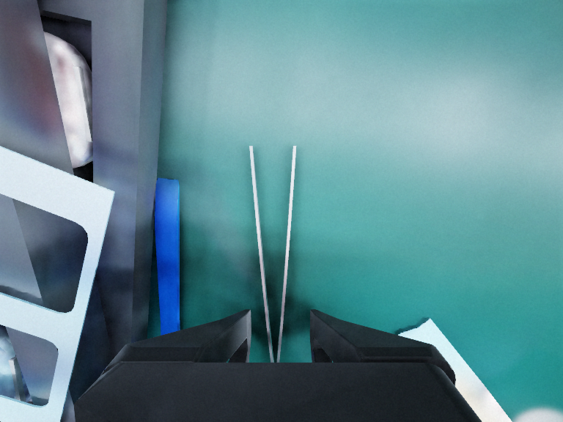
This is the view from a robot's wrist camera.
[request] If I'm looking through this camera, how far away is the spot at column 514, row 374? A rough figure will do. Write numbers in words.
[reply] fifteen centimetres
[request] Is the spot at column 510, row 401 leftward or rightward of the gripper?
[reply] right
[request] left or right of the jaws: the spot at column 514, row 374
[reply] right
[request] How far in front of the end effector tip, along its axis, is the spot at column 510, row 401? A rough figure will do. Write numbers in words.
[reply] one centimetre
